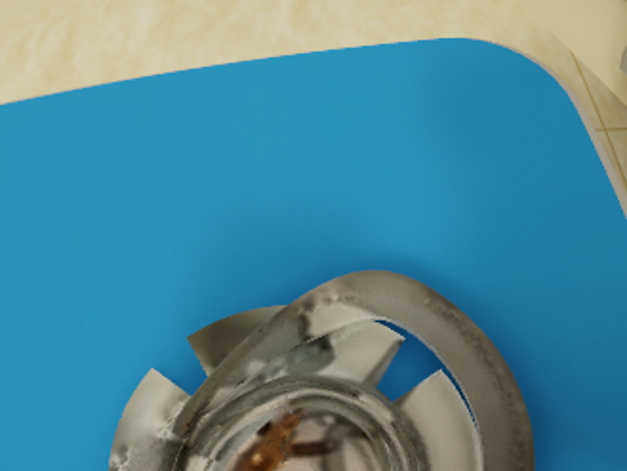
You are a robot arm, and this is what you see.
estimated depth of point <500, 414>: 130 mm
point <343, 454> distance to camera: 128 mm
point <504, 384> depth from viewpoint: 133 mm
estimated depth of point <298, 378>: 134 mm
